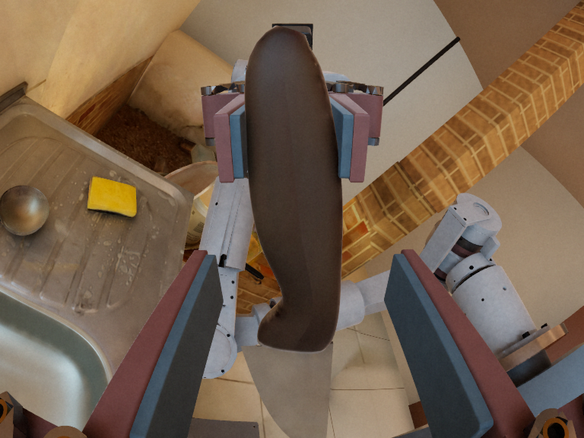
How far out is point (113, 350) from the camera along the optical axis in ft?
1.098

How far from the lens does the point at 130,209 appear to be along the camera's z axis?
0.493 m

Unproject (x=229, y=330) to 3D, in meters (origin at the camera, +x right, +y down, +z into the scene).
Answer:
(-0.065, 0.115, 0.274)

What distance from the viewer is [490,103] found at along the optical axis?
0.821 meters

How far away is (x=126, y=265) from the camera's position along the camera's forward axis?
0.442 metres

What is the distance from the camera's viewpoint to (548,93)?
2.230ft

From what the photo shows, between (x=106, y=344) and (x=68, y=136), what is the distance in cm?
46.0

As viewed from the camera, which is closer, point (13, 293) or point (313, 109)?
point (313, 109)

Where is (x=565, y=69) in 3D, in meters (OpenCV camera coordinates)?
(1.028, -0.562, 0.603)

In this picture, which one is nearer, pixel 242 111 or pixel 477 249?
pixel 242 111

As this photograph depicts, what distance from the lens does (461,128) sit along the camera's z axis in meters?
0.894

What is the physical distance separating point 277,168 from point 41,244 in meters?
0.472

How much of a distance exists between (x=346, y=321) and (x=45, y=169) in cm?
59.5

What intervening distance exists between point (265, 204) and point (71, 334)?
427 millimetres

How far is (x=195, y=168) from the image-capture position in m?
1.100

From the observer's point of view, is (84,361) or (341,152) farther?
(84,361)

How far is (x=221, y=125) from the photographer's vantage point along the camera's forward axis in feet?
0.244
